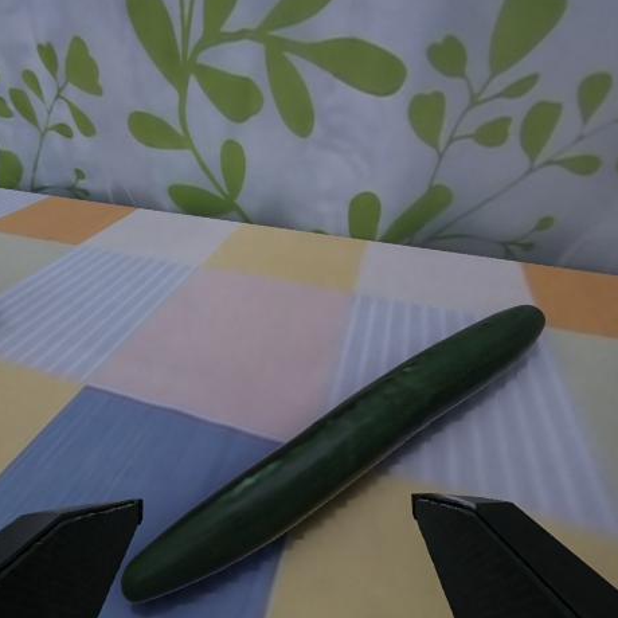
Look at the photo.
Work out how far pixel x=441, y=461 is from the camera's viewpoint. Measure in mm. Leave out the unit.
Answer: 176
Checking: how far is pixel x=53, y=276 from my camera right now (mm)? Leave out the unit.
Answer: 294
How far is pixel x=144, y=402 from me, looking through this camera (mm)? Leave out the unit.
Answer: 197
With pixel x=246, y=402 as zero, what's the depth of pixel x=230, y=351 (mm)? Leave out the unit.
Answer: 31
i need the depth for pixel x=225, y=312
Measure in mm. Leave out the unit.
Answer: 261
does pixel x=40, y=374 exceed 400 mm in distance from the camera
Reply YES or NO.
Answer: NO
